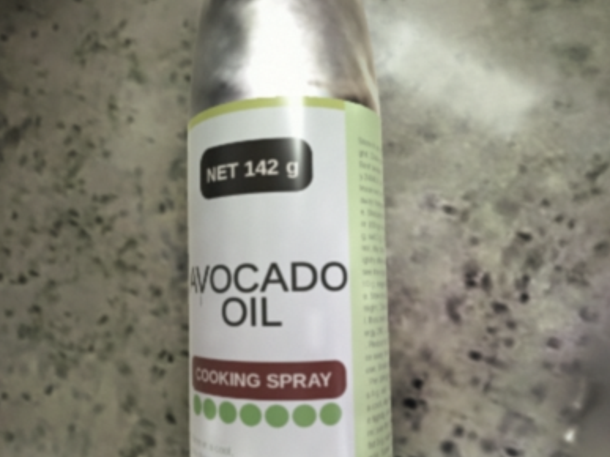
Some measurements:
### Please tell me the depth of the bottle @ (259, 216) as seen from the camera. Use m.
Around 0.121 m

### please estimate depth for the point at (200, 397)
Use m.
Around 0.126 m

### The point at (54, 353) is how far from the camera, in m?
Around 0.176 m

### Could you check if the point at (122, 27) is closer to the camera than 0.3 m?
Yes

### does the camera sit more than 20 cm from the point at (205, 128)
No

